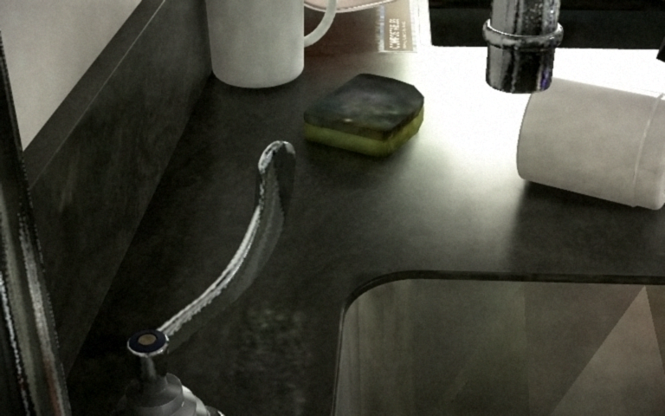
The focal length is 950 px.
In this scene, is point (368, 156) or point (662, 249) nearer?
point (662, 249)

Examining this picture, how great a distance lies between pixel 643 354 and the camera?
54.0cm

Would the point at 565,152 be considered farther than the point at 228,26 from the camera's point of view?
No

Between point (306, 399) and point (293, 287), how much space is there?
91 millimetres

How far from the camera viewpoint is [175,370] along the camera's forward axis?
0.452m

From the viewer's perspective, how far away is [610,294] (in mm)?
523

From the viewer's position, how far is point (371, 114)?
660mm

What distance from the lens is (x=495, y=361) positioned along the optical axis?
0.548 metres

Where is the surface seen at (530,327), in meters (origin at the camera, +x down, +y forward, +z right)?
(0.067, 0.536, 0.111)

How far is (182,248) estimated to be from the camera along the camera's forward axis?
1.796 feet

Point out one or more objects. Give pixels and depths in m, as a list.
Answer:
- sponge (378, 114): 0.660 m
- white upright mug (254, 27): 0.724 m

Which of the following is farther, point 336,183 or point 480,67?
point 480,67

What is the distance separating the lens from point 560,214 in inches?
22.75

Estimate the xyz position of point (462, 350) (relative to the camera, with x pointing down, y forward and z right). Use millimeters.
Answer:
(82, 546, 75)

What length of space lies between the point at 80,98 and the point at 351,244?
0.172 metres

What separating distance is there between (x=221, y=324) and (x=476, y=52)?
431 mm

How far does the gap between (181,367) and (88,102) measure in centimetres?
13.9

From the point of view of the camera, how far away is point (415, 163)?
0.639m
